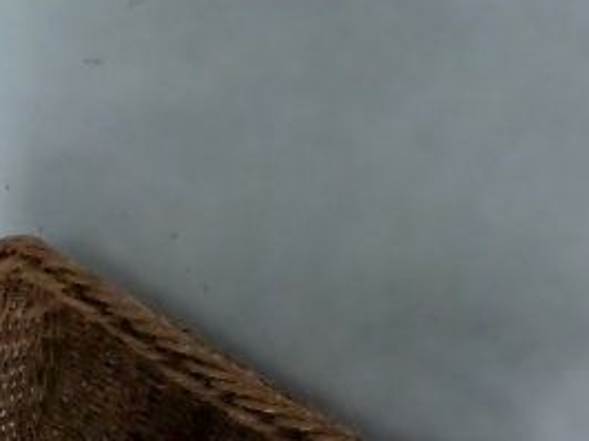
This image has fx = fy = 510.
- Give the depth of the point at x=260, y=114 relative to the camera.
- 223 millimeters from the camera.
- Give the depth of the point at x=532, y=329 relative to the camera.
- 207 millimeters from the camera.
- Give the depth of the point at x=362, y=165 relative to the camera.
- 216 millimeters from the camera.
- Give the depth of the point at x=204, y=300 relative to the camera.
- 239 millimeters from the camera.
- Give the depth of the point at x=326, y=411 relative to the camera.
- 232 millimeters from the camera.
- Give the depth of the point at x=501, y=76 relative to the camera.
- 198 millimeters from the camera.
